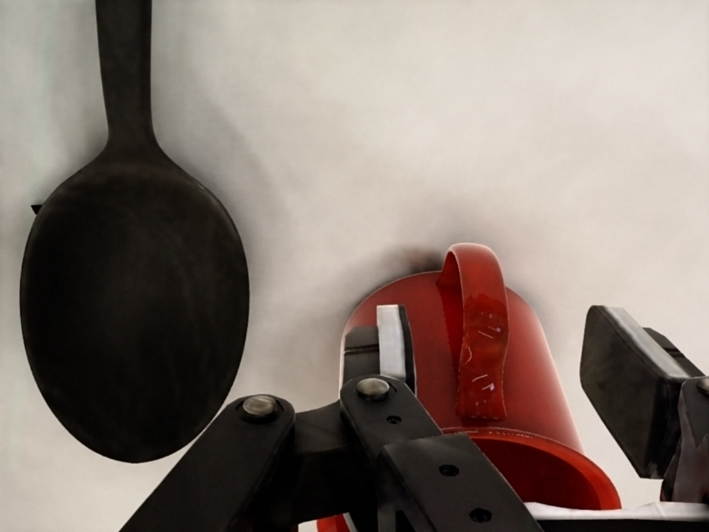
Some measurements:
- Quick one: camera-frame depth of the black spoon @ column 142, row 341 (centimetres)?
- It's 26.1 cm away.
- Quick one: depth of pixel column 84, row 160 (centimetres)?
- It's 23.5 cm away.
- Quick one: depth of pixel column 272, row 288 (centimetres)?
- It's 26.6 cm away.
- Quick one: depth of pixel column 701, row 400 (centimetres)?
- It's 11.9 cm away.
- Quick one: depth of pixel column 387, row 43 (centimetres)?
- It's 21.0 cm away.
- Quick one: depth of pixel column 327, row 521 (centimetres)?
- It's 21.6 cm away.
